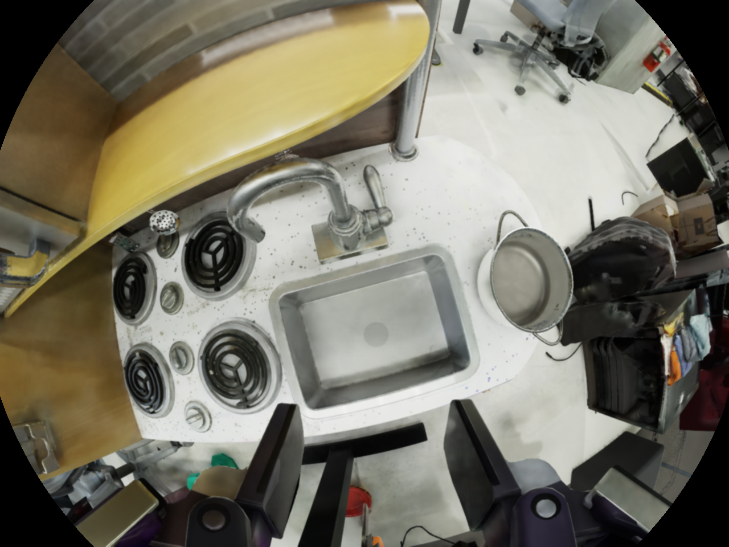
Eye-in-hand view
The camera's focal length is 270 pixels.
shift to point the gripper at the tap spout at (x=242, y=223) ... Left 3.8 inches; up 2.5 inches
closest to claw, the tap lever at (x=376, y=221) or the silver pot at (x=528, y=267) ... The tap lever
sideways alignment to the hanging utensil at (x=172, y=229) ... Left 10.7 inches
